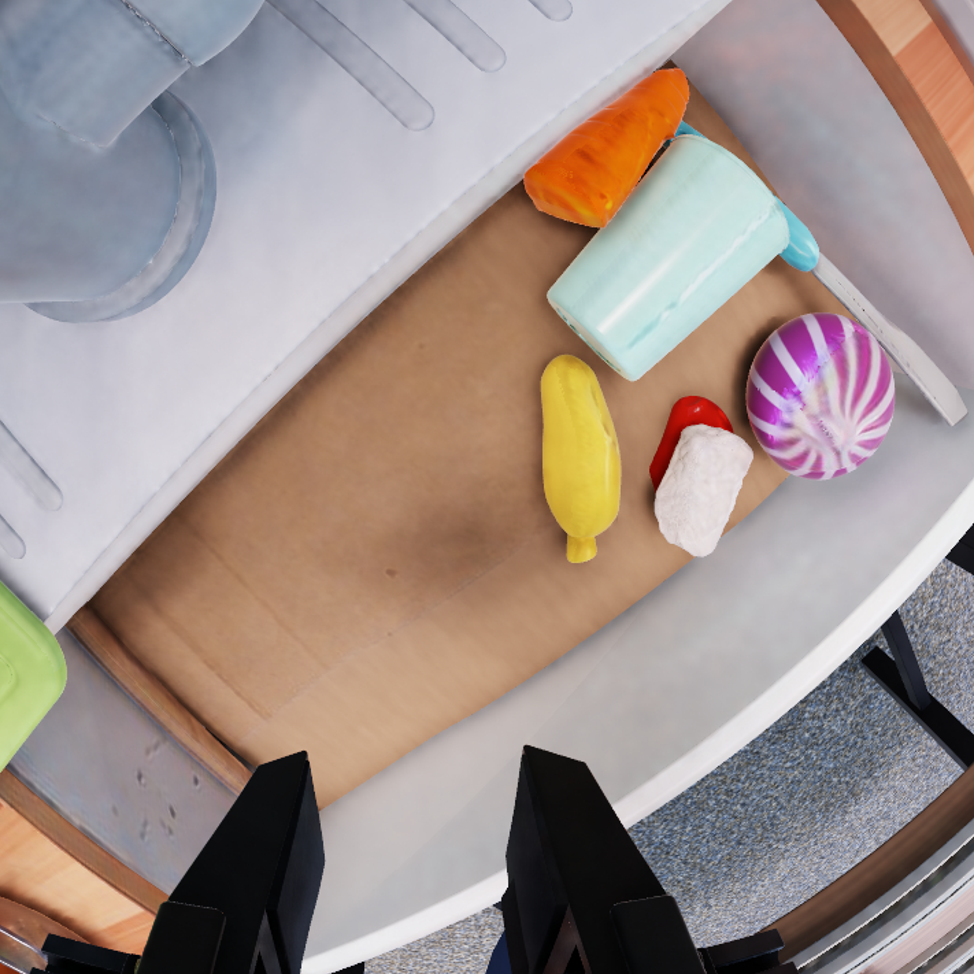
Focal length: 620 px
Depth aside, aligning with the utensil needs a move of 5.8 inches to the right and 3.3 inches up.
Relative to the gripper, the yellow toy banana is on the right.
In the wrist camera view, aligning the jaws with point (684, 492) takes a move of 3.4 inches to the right and 1.0 inches up.
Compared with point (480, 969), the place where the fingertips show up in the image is higher.
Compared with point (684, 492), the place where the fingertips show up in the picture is lower.
